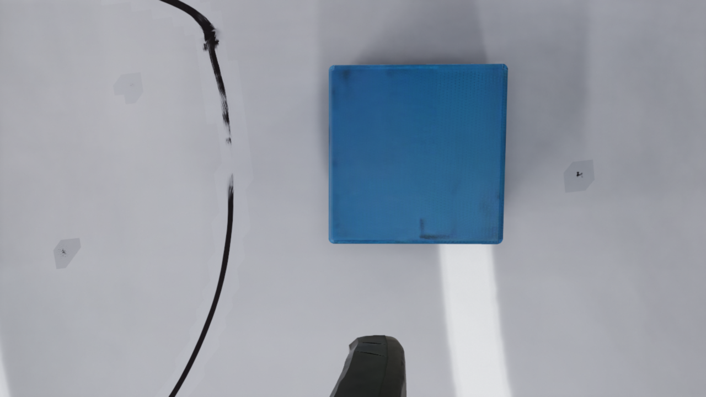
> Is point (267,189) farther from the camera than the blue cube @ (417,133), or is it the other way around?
Point (267,189).
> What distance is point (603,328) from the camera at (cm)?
28.5cm.
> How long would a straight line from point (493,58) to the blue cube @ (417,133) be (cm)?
6.1cm.
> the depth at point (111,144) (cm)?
28.5cm.
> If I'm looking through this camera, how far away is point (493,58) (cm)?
27.5cm.
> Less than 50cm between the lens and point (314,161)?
Yep.
